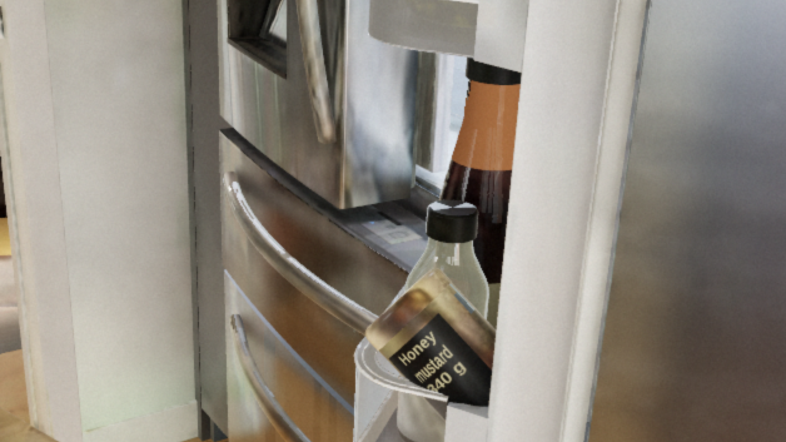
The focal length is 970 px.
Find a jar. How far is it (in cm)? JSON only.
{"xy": [446, 357], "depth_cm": 51.6}
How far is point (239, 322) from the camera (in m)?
1.556
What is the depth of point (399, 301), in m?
0.518
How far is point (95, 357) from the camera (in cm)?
198.9
